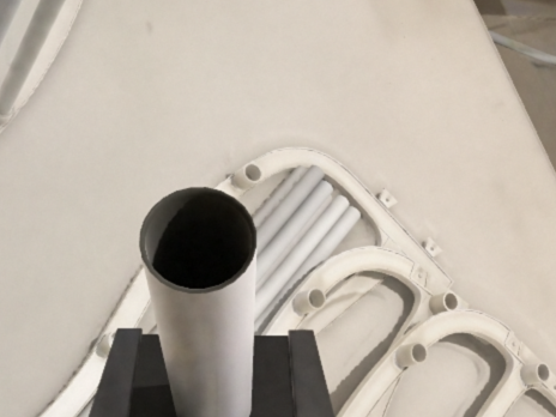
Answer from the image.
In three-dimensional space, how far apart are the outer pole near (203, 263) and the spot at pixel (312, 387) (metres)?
0.05 m
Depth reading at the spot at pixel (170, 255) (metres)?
0.11 m
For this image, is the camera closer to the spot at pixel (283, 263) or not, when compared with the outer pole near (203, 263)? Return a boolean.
False
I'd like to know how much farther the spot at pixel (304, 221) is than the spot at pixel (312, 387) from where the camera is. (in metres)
0.52 m
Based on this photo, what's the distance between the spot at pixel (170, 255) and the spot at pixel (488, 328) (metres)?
0.62 m
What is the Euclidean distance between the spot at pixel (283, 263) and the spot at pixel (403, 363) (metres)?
0.10 m
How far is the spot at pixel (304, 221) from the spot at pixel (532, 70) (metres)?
1.36 m
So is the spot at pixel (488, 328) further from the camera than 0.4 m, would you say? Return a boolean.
True
